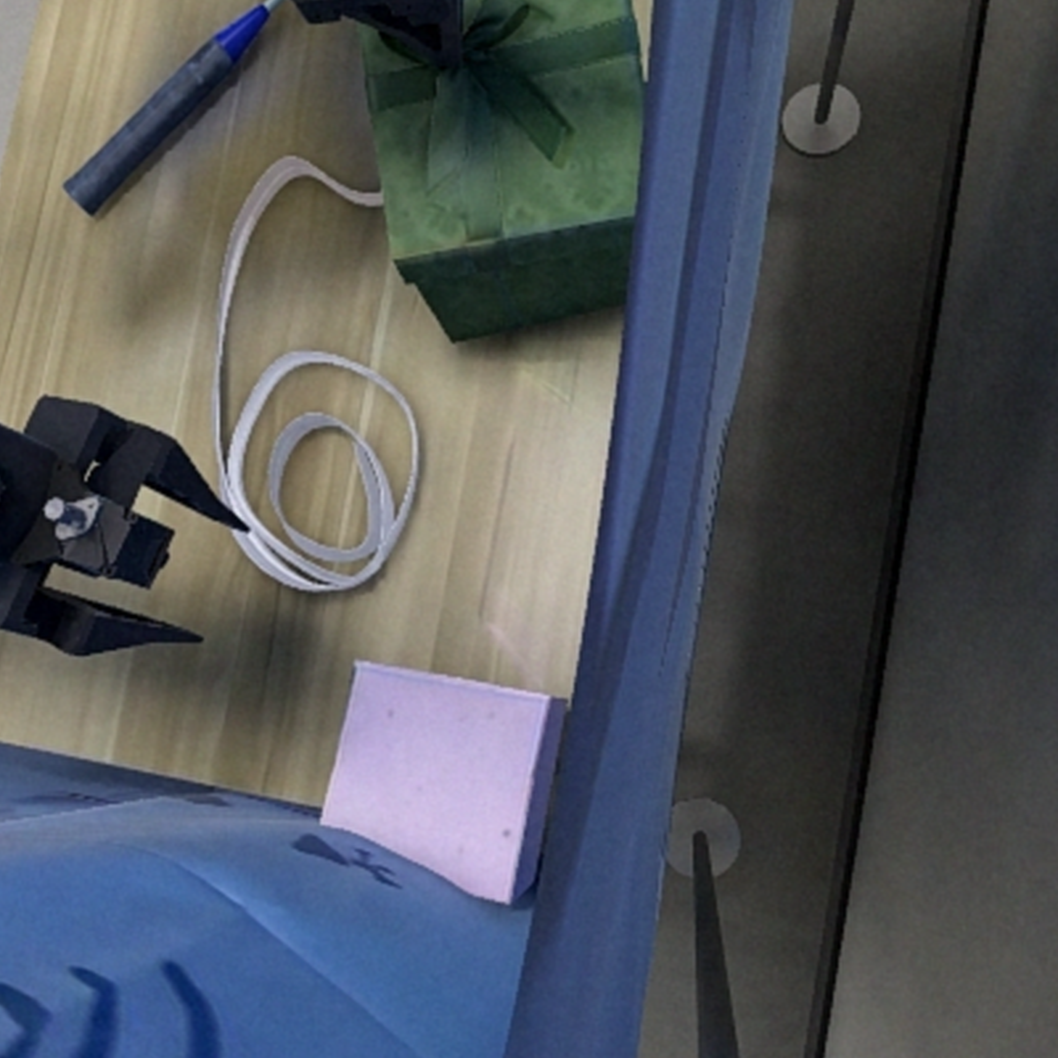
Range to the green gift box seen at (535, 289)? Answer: approximately 20.3 in
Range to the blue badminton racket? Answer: approximately 23.6 in
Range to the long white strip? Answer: approximately 23.4 in
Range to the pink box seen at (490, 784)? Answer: approximately 18.4 in
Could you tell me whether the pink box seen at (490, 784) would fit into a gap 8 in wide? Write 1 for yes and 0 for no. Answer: 1
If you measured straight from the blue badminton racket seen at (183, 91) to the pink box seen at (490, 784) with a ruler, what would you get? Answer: approximately 22.2 in
